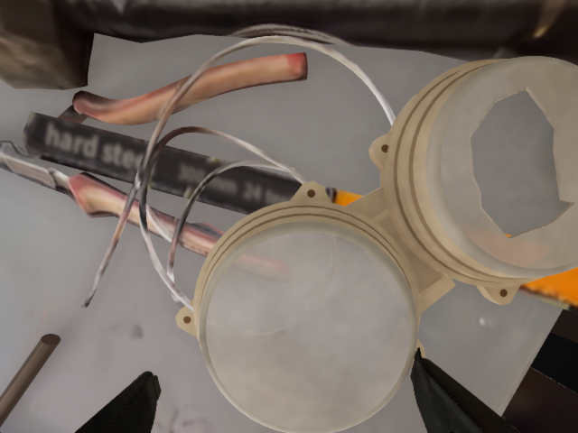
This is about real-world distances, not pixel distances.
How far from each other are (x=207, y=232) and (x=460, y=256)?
10.6 centimetres

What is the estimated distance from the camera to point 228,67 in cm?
11.5

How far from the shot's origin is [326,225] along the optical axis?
0.284 ft

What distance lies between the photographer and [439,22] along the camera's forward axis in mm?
99

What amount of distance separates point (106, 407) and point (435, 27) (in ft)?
0.581

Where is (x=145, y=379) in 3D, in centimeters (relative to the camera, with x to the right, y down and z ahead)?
(-4.8, 5.4, 8.1)

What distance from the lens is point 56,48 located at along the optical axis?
11.4cm

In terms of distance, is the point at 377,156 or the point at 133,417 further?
the point at 377,156

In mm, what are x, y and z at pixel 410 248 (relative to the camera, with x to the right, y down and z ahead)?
(53, 14, 105)

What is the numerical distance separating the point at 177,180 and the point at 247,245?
0.191 feet

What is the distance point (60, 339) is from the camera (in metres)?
0.122

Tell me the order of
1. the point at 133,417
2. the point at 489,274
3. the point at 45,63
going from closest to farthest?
the point at 133,417 < the point at 489,274 < the point at 45,63

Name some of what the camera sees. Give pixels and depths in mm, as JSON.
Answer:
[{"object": "hacksaw blade", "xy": [120, 160], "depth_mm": 120}, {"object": "pink handled pliers", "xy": [107, 197], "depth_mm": 119}, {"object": "coiled wire", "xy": [140, 175], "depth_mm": 113}]

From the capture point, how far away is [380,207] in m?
0.106

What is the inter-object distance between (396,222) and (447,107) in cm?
4.5

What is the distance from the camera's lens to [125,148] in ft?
0.394

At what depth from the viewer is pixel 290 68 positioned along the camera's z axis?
0.384 feet

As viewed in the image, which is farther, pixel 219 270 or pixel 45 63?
pixel 45 63
